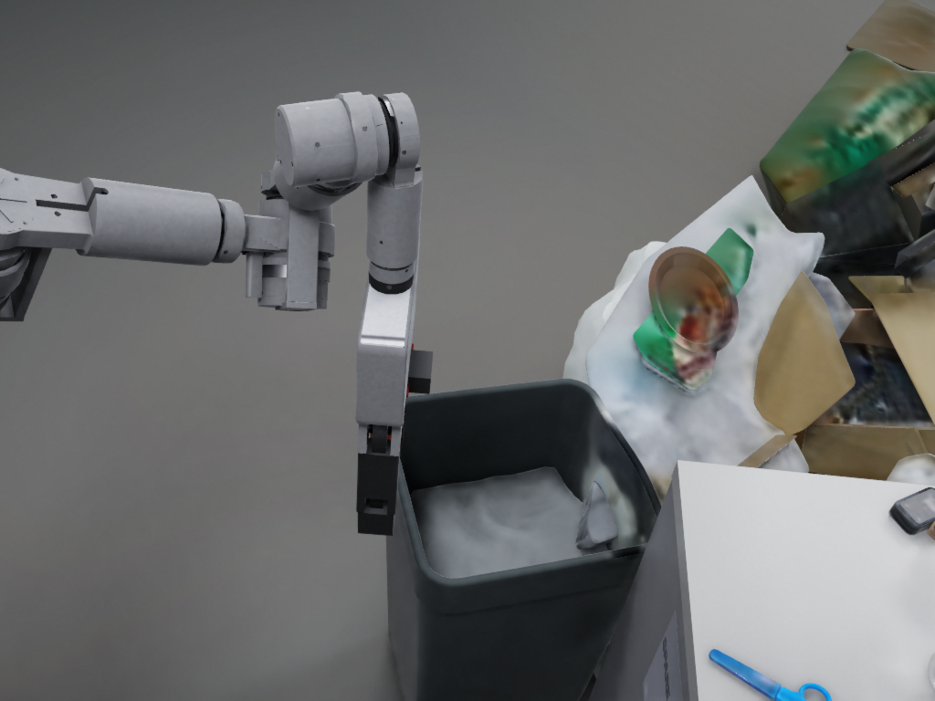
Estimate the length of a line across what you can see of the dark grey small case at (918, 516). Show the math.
Actual size ≈ 4.3 cm
Edge pixels: (909, 495), (924, 530)
Size in the image = √((924 − 909)² + (530 − 495)²) = 38 px
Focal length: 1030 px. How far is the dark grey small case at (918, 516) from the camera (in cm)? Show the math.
Distance from the camera = focal length × actual size / size in the image = 1030 × 4.3 / 38 = 116.6 cm
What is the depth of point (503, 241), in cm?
285.7
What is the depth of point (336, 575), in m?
2.05
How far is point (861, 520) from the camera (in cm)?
120.5
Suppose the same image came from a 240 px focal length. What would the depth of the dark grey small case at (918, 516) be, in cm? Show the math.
Distance from the camera = focal length × actual size / size in the image = 240 × 4.3 / 38 = 27.2 cm
